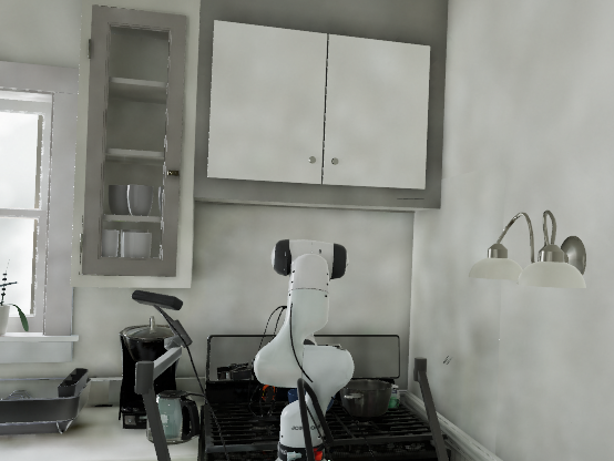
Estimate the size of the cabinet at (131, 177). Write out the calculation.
True span: about 89.0 cm
Opposite edges: (127, 275), (138, 10)
Span in pixels = sqrt((138 - 127)^2 + (275 - 10)^2) = 265 px
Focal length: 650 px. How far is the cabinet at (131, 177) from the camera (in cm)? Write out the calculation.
Distance = focal length * true span / span in pixels = 650 * 89.0 / 265 = 218.3 cm
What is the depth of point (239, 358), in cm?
243.5
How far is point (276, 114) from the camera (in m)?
2.296
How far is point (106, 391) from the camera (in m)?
2.422
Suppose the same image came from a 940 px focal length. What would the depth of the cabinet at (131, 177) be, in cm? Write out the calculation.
Distance = focal length * true span / span in pixels = 940 * 89.0 / 265 = 315.7 cm
